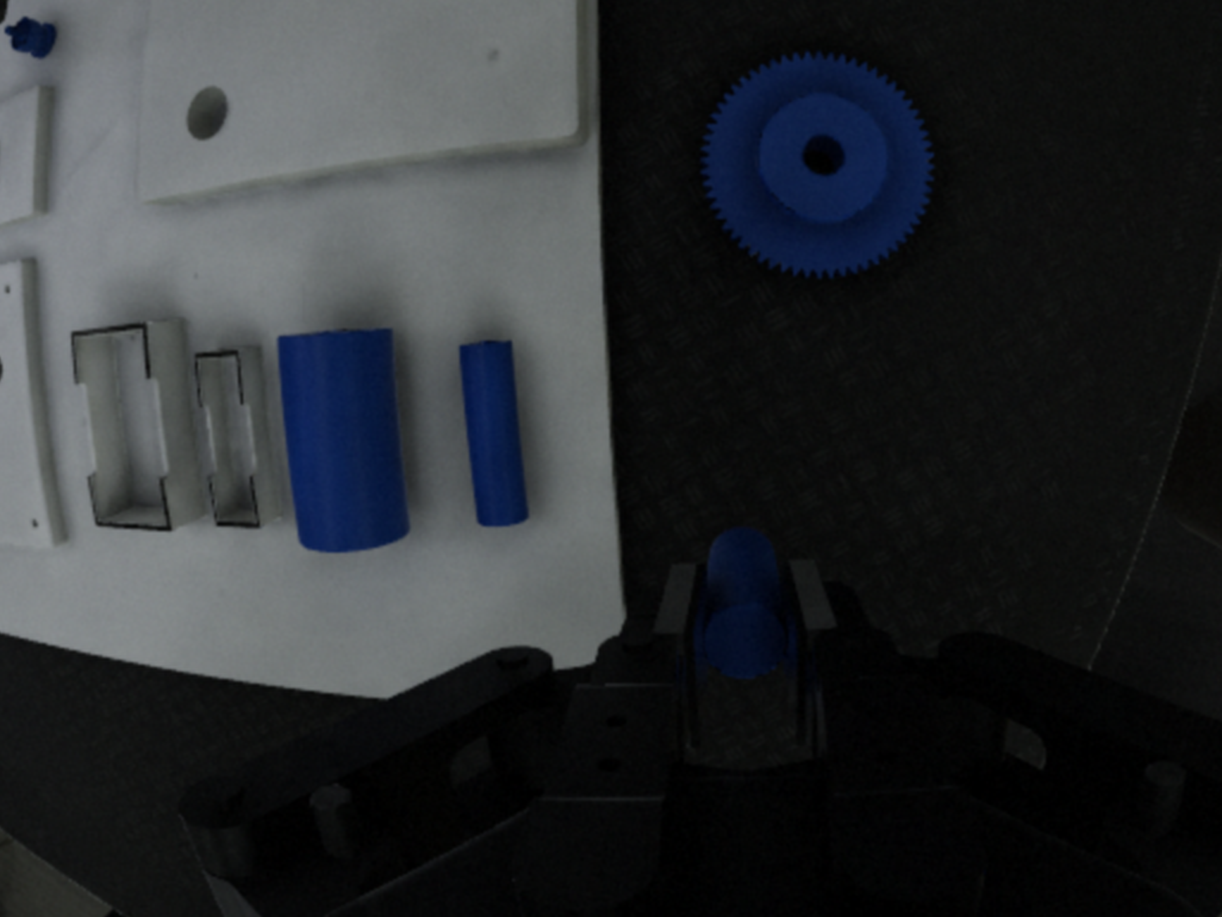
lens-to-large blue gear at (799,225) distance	20 cm
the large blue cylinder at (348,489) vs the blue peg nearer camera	the blue peg
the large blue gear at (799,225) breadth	6 cm
